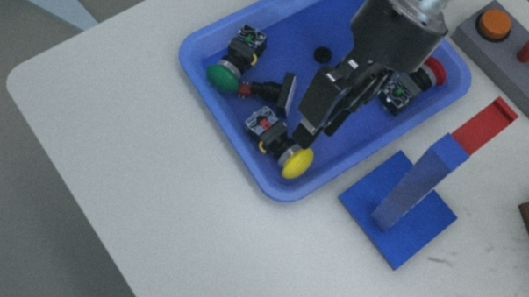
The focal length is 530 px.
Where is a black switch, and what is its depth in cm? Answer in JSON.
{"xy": [279, 95], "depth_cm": 58.5}
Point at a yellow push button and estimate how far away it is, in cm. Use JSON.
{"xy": [288, 152], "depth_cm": 55.3}
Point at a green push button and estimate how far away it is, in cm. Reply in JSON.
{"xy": [254, 44], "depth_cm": 60.3}
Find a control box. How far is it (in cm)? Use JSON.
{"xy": [495, 57], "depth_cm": 63.8}
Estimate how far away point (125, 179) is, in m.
0.561
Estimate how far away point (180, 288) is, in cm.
52.4
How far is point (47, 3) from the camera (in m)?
1.415
